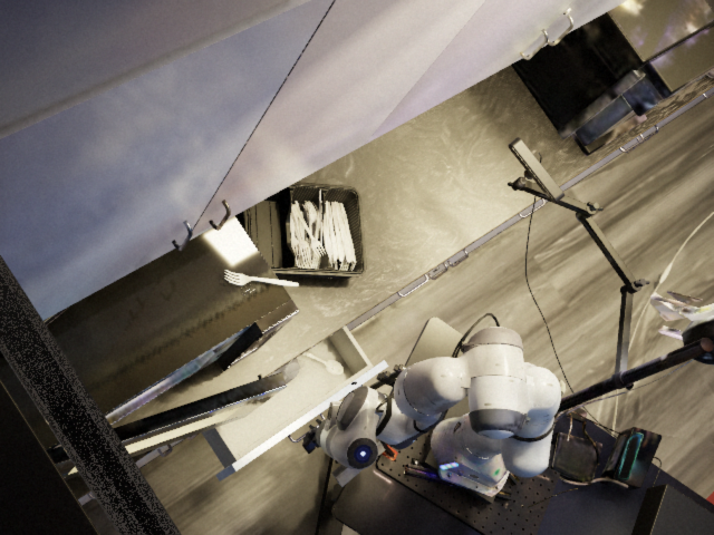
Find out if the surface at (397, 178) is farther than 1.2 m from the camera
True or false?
true
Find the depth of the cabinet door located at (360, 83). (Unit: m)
1.81 m
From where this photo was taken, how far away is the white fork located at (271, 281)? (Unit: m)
2.26 m
